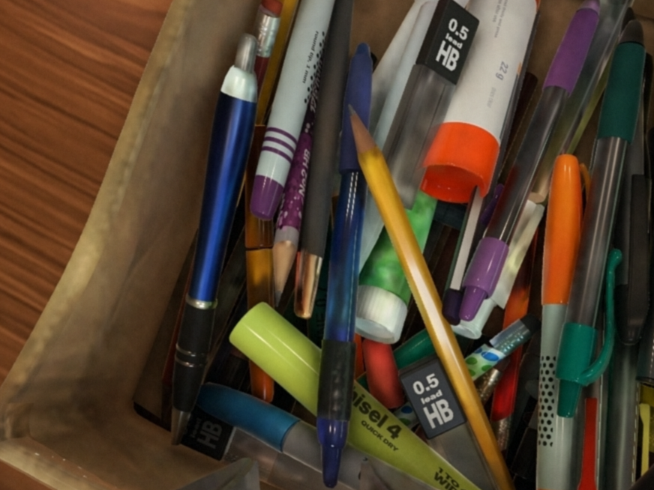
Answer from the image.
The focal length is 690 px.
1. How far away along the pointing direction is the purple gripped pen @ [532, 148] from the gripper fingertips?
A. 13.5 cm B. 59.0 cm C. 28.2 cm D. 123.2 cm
A
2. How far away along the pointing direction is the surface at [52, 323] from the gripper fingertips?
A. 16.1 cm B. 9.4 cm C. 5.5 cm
C
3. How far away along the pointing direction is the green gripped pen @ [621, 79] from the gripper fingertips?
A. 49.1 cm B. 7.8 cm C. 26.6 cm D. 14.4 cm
D
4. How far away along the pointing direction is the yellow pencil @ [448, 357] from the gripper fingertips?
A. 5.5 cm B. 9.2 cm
B
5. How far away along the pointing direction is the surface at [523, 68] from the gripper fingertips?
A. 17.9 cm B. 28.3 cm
A
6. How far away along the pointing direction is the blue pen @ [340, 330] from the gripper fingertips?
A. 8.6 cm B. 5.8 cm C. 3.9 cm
A
